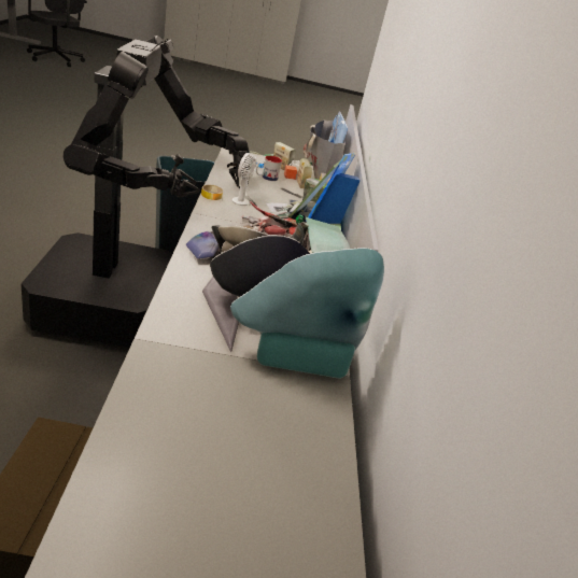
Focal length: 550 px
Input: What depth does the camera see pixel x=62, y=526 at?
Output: ~1.02 m.
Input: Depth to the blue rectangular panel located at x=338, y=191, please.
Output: ~2.19 m.
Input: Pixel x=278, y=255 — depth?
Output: ~1.53 m.
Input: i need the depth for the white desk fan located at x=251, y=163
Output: ~2.21 m.
